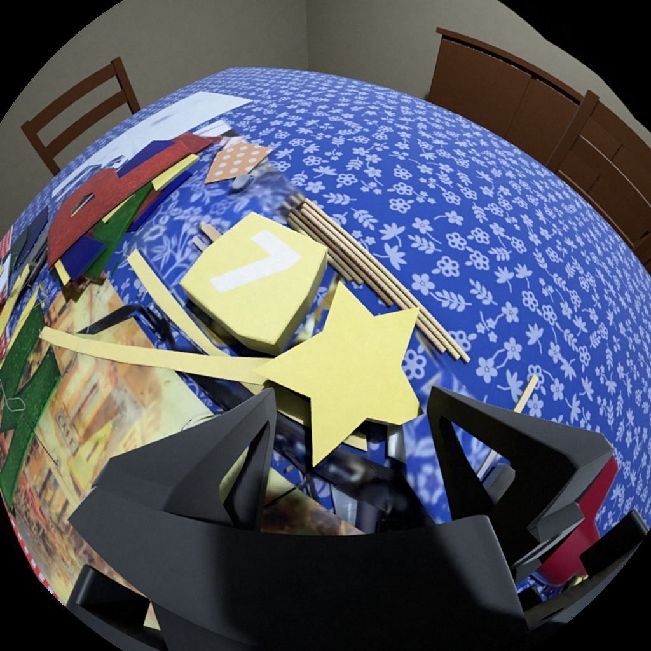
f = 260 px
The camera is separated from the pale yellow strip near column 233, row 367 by 0.144 m.
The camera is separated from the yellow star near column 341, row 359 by 0.123 m.
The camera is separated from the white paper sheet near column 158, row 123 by 0.310 m.
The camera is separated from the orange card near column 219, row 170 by 0.226 m.
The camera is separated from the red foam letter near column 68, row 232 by 0.175 m.
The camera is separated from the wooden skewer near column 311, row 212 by 0.196 m.
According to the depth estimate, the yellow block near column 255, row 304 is 0.143 m from the camera.
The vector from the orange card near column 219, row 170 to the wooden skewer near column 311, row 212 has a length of 0.125 m.
